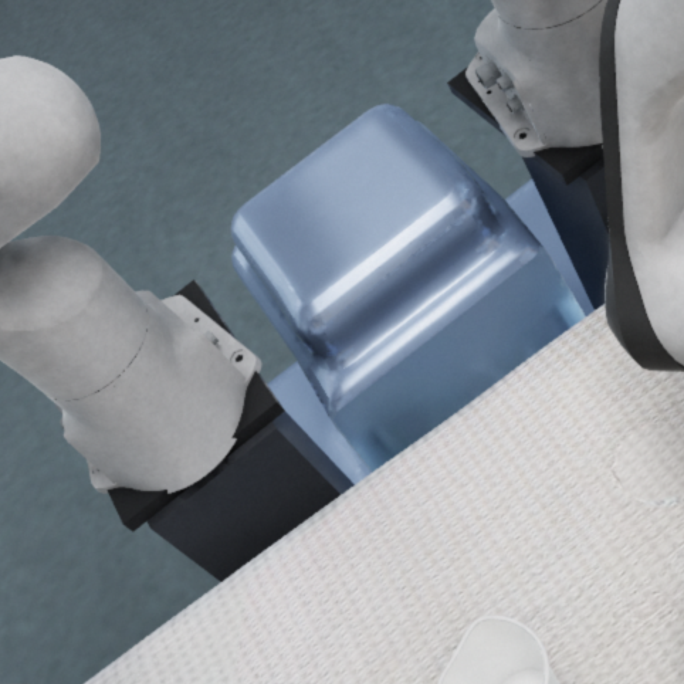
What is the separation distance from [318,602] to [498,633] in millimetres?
191

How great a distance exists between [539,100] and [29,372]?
494mm

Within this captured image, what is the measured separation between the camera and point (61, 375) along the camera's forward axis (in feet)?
2.927

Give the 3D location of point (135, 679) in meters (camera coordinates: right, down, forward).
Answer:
(-0.164, 0.268, 0.931)

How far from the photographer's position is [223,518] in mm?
1052

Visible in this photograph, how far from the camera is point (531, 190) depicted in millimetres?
1632

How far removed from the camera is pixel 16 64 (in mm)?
771

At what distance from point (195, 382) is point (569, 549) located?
35.0 cm

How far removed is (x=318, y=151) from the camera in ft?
3.770

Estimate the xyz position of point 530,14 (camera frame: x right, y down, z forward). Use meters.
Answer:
(0.157, -0.274, 0.915)

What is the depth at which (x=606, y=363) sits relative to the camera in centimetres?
89.3

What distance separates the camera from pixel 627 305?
657 mm

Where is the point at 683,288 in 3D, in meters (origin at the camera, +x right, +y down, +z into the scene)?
(0.197, -0.031, 0.636)

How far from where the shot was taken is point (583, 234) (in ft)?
3.794

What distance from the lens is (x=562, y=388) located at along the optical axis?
2.945 feet

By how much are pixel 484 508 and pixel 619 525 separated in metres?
0.107

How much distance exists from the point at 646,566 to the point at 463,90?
0.541 m
